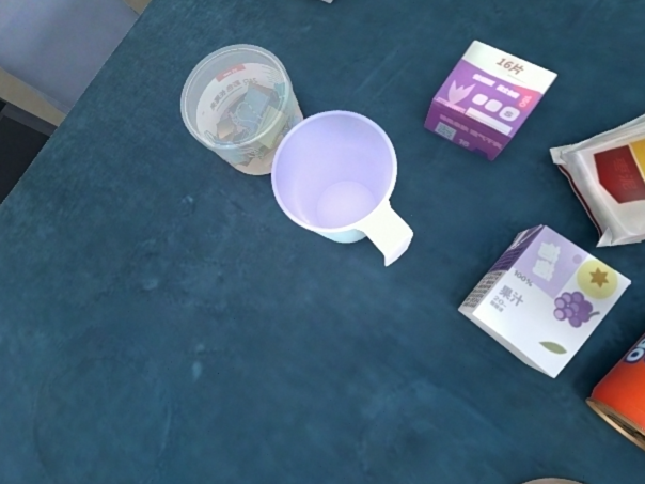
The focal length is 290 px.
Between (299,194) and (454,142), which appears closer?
(299,194)

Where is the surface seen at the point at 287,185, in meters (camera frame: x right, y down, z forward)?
(-0.025, -0.041, 0.210)

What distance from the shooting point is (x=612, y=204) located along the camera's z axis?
21.8cm

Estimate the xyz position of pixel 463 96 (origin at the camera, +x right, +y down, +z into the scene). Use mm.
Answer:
(116, -119, 236)

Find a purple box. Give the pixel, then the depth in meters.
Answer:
[483,98], 0.233 meters

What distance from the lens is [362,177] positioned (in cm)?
26.5

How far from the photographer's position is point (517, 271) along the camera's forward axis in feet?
0.698

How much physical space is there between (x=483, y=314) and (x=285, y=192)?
0.168 meters

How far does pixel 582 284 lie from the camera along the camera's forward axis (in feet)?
0.670

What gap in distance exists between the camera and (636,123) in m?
0.228

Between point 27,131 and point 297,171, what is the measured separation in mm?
476

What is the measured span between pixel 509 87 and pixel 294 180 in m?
0.187

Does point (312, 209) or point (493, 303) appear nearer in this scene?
point (493, 303)

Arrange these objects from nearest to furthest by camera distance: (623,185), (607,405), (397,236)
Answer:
(397,236)
(607,405)
(623,185)

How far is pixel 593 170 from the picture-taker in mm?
225

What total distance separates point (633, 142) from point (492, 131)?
4.02 inches

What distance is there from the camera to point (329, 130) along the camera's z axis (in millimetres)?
205

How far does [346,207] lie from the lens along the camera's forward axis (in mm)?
279

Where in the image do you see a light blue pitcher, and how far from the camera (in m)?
[314, 176], 0.252 m
